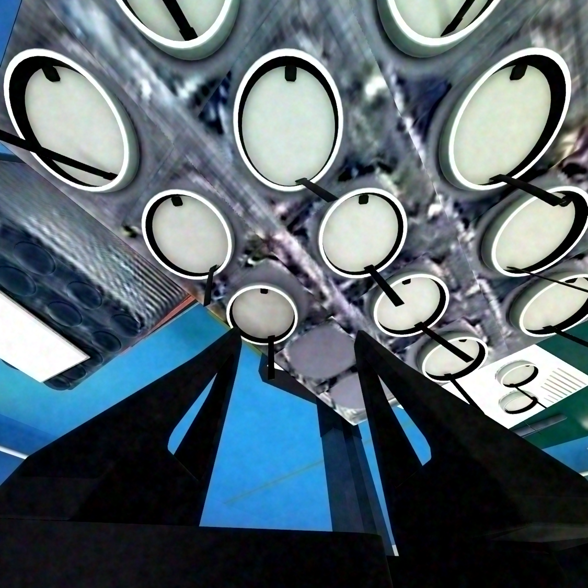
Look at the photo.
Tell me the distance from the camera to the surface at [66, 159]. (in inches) Roughly 2.9 inches
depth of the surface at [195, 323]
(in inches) Roughly 47.0 inches
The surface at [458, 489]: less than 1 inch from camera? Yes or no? No
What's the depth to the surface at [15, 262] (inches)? Roughly 10.9 inches
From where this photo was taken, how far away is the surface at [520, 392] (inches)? Roughly 10.9 inches
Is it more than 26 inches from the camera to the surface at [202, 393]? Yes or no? Yes
